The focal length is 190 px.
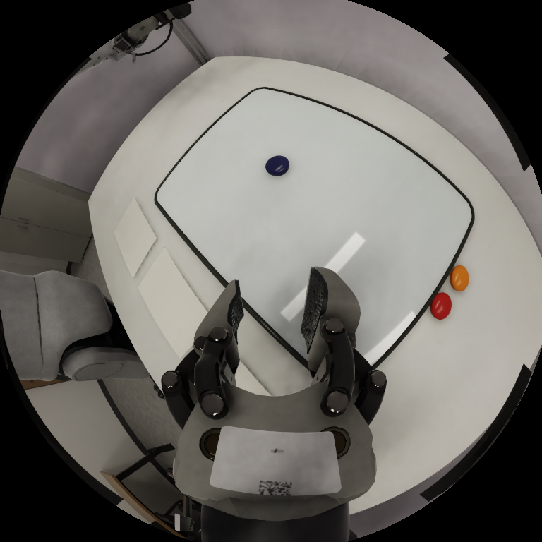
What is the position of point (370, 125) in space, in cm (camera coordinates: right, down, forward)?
(13.6, -19.8, 18.8)

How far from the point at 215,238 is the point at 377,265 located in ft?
0.63

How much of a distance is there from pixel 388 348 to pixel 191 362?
18.9 centimetres

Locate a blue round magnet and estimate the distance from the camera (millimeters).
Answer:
[278, 169], 210 millimeters

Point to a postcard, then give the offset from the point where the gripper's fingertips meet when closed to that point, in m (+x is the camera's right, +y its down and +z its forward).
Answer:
(173, 310), offset (-0.140, 0.049, 0.117)

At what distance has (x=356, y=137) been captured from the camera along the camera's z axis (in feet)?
0.64

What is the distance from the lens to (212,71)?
0.31 metres

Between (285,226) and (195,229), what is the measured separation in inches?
4.94

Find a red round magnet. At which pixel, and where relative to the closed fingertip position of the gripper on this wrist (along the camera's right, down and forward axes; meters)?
(438,306), offset (0.176, 0.030, 0.017)

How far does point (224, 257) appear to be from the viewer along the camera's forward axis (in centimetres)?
23.1

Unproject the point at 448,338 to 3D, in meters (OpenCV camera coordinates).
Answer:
(0.207, 0.079, 0.149)

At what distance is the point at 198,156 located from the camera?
10.36 inches

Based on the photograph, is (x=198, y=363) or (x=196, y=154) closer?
(x=198, y=363)

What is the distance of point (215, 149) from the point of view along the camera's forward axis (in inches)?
10.01

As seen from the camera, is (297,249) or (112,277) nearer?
(297,249)

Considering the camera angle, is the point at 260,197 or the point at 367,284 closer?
the point at 367,284

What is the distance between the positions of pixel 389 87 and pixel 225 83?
0.34 metres

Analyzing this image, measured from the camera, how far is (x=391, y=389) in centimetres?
16.4

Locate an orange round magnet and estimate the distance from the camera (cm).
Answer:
[456, 274], 14.5 cm

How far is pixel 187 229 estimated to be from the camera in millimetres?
252

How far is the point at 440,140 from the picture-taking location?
0.16 meters
